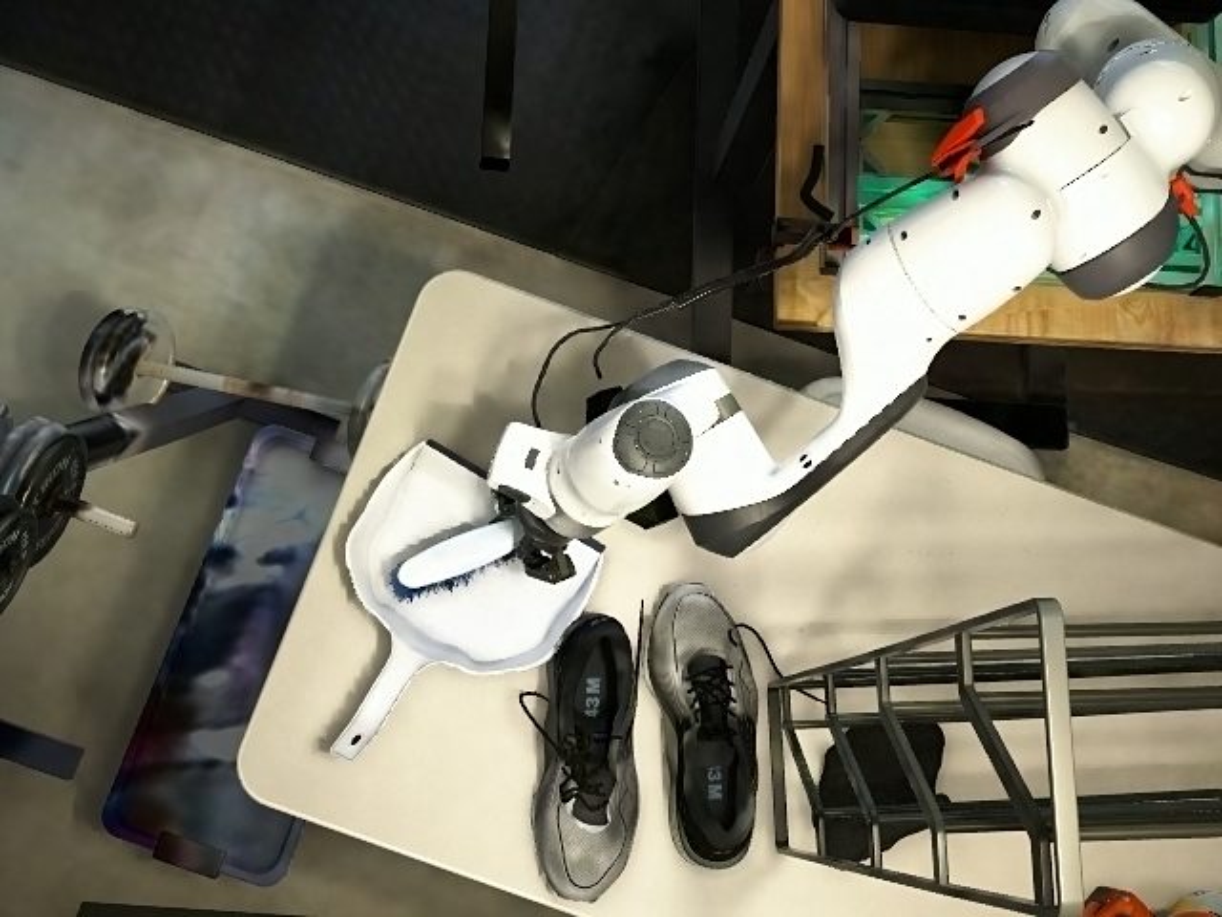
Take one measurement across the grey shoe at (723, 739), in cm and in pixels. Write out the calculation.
Real span ≈ 28.1 cm
Opposite edges: (697, 582), (743, 857)
Span in the image = sqrt((743 - 697)^2 + (857 - 582)^2) = 279 px
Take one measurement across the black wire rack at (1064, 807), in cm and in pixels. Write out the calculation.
Real span ≈ 17.9 cm
Opposite edges: (994, 611), (994, 907)
Span in the image = 907 - 611 = 296 px
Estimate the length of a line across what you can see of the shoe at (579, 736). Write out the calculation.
Real span ≈ 28.3 cm
Opposite edges: (577, 617), (582, 901)
Span in the image = sqrt((582 - 577)^2 + (901 - 617)^2) = 284 px
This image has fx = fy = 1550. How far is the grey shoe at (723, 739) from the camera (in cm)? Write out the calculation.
Distance from the camera = focal length * real span / span in the image = 1550 * 28.1 / 279 = 156.1 cm
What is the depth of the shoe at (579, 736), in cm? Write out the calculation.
Distance from the camera = focal length * real span / span in the image = 1550 * 28.3 / 284 = 154.5 cm
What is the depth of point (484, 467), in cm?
167.2
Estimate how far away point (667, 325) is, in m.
2.63
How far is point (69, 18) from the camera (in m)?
2.64
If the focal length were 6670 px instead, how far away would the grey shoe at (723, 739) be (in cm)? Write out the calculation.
Distance from the camera = focal length * real span / span in the image = 6670 * 28.1 / 279 = 671.8 cm
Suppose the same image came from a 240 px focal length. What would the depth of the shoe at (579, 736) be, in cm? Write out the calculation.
Distance from the camera = focal length * real span / span in the image = 240 * 28.3 / 284 = 23.9 cm
